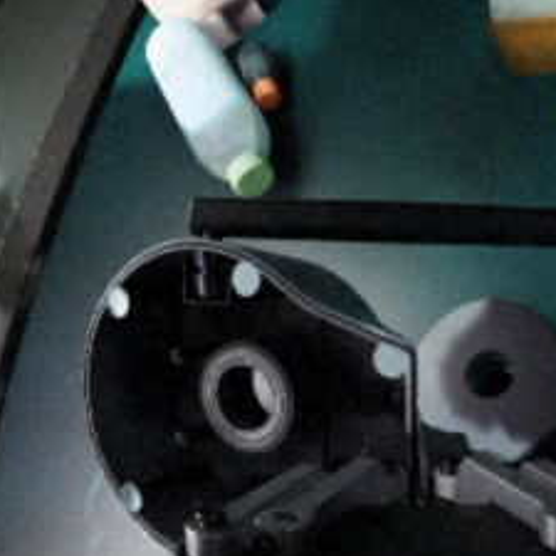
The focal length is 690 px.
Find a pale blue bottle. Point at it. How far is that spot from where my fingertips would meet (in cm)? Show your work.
Where the fingertips would meet: pixel (412, 428), depth ~ 22.9 cm
Pale blue bottle: pixel (216, 100), depth ~ 66.1 cm
Forward = object depth - fingertip depth = 66.1 - 22.9 = 43.2 cm
Right of the fingertips ~ -17.5 cm
Down from the fingertips ~ -21.3 cm
Total distance = sqrt(forward**2 + right**2 + down**2) = sqrt(43.2**2 + (-17.5)**2 + (-21.3)**2) = 51.2 cm
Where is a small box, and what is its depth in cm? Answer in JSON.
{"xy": [213, 6], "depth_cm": 77.0}
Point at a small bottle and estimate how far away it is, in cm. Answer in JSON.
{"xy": [250, 65], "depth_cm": 72.9}
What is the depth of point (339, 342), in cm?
26.9
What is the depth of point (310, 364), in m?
0.273
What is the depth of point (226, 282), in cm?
24.3
